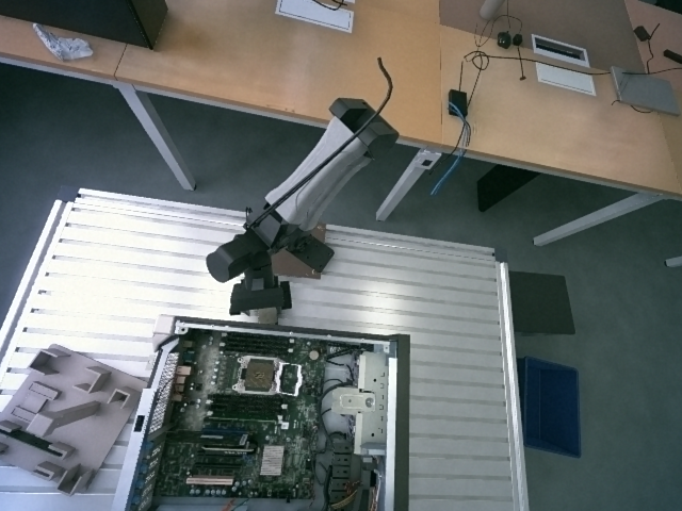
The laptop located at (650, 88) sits 134.2 centimetres from the camera.
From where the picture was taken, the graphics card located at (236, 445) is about 54.5 centimetres away.
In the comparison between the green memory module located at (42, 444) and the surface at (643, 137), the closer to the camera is the green memory module located at (42, 444).
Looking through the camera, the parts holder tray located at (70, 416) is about 52.8 centimetres away.
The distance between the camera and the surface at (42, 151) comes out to 152.9 centimetres.
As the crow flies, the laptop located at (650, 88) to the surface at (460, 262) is 142.3 centimetres.
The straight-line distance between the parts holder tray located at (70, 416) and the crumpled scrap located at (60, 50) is 99.9 centimetres.
